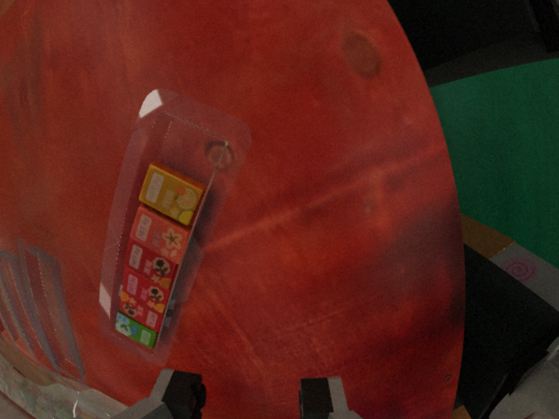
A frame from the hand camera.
Q1. What depth does the camera see the green packet at <123, 321> at in m? Tell me briefly.
A1. Its depth is about 0.109m.

Q2. What depth does the camera see the point at <386, 275> at in m? Tell me briefly.
A2. Looks like 0.110m.

Q3. Give me the range from the camera to the clear plastic tray at <175, 140>. (Unit: m) Tell me briefly.
A3. Around 0.093m.

